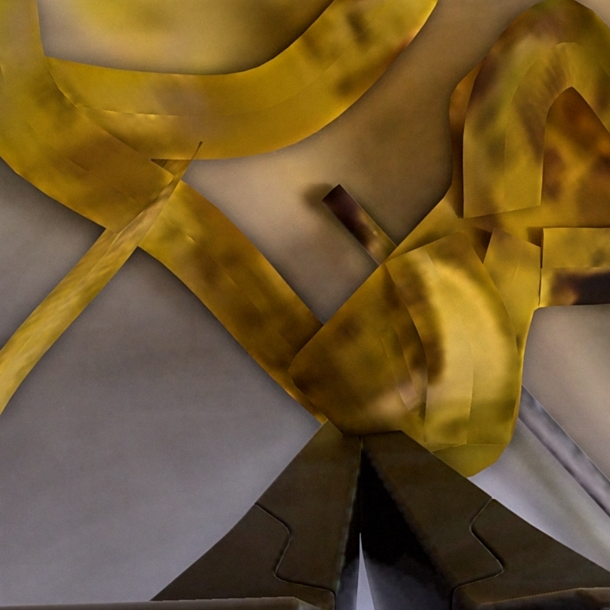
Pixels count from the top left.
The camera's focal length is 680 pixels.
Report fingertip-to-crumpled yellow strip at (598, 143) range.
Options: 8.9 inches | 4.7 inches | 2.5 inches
2.5 inches
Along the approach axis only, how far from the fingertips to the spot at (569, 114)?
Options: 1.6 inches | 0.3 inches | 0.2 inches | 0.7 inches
0.7 inches
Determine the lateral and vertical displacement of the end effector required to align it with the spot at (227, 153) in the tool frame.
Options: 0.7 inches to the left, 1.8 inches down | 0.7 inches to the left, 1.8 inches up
0.7 inches to the left, 1.8 inches up
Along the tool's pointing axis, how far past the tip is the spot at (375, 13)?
0.5 inches
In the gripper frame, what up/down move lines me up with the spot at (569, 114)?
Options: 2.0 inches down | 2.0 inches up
2.0 inches up
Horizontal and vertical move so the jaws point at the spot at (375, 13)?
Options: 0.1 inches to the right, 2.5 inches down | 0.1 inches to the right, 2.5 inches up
0.1 inches to the right, 2.5 inches up
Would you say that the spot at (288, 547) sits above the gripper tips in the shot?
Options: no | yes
no
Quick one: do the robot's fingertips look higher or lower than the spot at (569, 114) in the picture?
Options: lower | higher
lower
